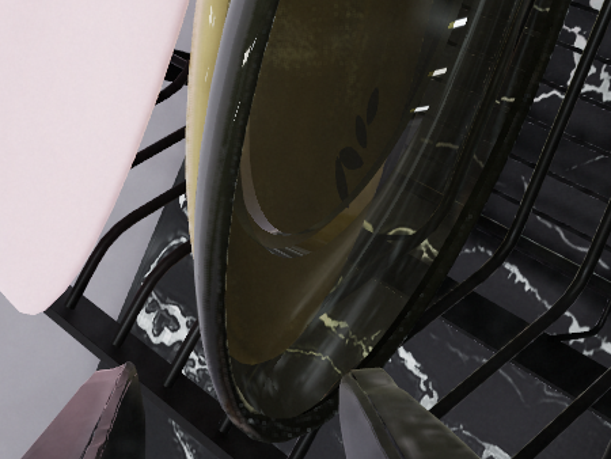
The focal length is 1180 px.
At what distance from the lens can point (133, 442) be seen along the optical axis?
13.6 centimetres

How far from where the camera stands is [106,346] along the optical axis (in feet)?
0.90

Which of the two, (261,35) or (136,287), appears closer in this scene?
(261,35)

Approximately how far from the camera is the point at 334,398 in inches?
8.67

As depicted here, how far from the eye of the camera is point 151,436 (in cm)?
64.5

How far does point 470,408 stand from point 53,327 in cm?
25.6

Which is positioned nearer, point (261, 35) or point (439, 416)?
point (261, 35)

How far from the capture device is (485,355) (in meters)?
0.51

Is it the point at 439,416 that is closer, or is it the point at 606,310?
the point at 439,416

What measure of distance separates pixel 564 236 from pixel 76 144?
340 millimetres

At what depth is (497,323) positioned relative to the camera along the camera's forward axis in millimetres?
435

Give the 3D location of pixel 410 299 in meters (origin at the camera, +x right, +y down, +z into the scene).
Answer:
(0.023, 0.015, 0.254)

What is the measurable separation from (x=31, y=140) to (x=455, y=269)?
35.3 cm

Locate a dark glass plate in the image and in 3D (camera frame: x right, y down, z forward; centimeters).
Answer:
(383,95), at (1.5, -2.5, 22.1)

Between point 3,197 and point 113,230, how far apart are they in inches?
3.16

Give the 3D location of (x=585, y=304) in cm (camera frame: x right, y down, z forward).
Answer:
(11.4, 3.1, 48.3)

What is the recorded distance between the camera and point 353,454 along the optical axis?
139 mm

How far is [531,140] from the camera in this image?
50.2 cm
